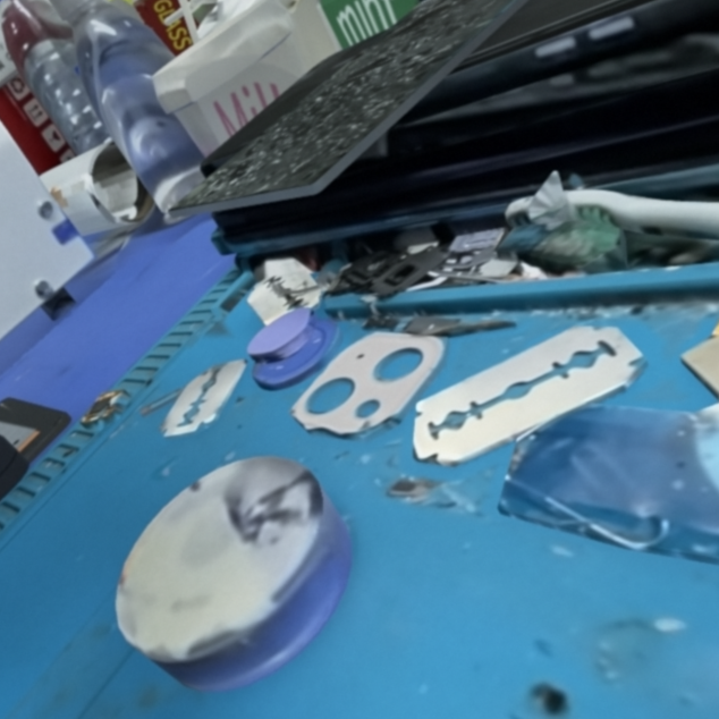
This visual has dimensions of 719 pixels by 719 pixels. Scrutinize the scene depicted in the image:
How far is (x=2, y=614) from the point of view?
164 mm

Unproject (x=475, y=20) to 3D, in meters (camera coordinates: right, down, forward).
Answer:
(0.032, -0.095, 0.206)

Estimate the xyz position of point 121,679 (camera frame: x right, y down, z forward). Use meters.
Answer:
(-0.048, 0.065, 0.126)

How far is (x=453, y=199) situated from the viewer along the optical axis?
20.1 cm

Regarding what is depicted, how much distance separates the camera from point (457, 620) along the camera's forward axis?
0.344 ft

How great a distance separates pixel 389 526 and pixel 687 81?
11.5cm

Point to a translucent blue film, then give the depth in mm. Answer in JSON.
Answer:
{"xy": [624, 479], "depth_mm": 111}

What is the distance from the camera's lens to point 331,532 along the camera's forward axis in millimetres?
120

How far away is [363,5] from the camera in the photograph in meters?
0.338

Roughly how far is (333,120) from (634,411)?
0.384 feet

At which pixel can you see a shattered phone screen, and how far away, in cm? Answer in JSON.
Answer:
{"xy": [445, 26], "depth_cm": 22.0}

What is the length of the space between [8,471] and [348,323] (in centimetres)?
12.6

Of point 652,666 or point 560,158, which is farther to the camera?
point 560,158

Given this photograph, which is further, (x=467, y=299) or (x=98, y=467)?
(x=98, y=467)

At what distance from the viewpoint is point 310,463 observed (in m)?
0.156

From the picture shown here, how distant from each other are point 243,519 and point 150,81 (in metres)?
0.328

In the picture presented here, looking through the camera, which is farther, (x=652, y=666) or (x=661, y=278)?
(x=661, y=278)

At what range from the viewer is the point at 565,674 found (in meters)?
0.091

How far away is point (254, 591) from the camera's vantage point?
10.9 centimetres

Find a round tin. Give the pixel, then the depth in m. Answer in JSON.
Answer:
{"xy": [245, 574], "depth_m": 0.113}
